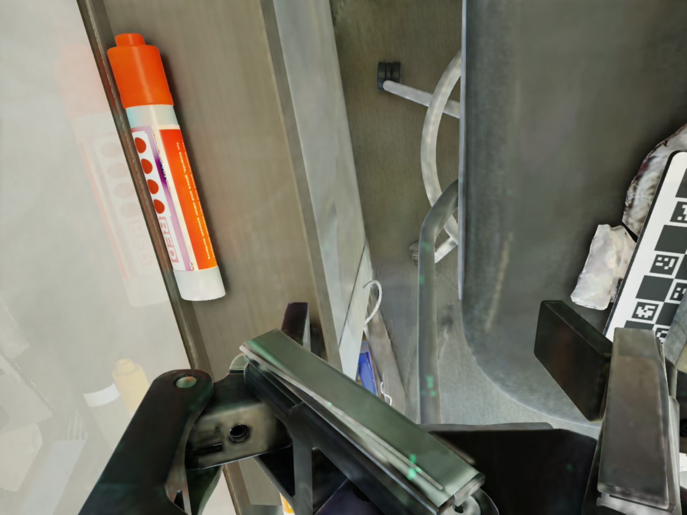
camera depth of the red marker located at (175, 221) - 21.9 centimeters.
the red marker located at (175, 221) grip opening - 2.2 centimeters.
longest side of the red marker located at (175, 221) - 9.6 centimeters.
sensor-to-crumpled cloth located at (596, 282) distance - 34.0 centimeters.
